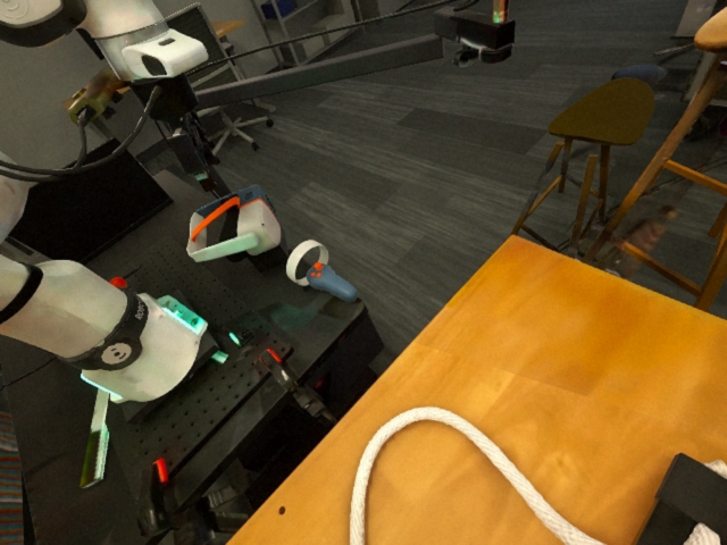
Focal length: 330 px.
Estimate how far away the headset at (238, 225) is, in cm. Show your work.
True size ≈ 18.4 cm
Edge pixels: (187, 246), (275, 211)
Size in pixels = √((275 - 187)² + (246 - 211)²) = 95 px
Distance from the camera = focal length · true size / size in pixels = 330 · 18.4 / 95 = 63.9 cm
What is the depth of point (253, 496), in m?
1.060
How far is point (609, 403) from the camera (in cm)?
39.6
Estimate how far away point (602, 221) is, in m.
1.402
